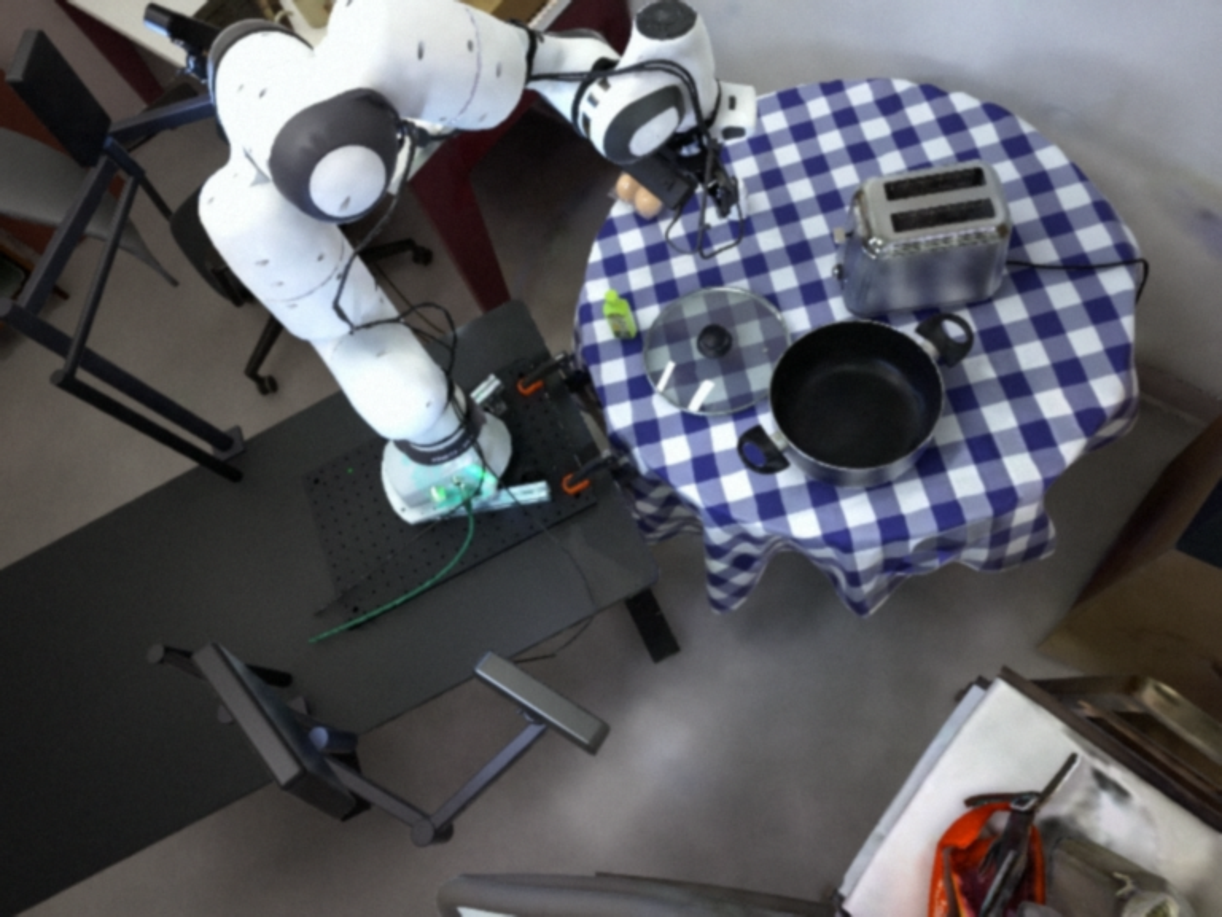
Would the silver toaster seen at <885, 250> make it through a 0.63 m-wide passage?
Options: Yes | No
Answer: Yes
In this picture, how far from the camera is the silver toaster seen at <885, 250>?
Options: 0.582 m | 1.132 m | 4.274 m | 2.199 m
Answer: 1.132 m
